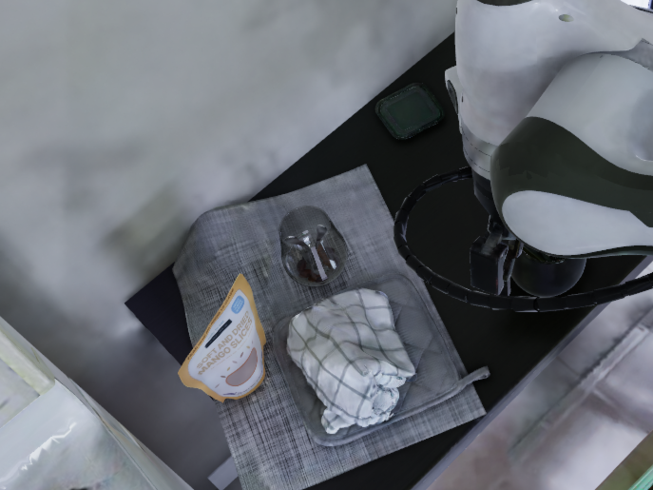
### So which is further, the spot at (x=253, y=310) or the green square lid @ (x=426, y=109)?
the green square lid @ (x=426, y=109)

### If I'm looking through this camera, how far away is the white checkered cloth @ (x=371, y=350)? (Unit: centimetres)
about 112.2 centimetres

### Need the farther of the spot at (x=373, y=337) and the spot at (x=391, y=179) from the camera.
the spot at (x=391, y=179)

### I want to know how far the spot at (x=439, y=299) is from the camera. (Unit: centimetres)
about 121.4 centimetres

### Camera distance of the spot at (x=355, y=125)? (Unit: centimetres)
about 140.3 centimetres

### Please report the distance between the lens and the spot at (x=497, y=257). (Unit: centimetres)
about 74.1 centimetres

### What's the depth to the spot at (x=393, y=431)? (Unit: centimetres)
about 112.4 centimetres

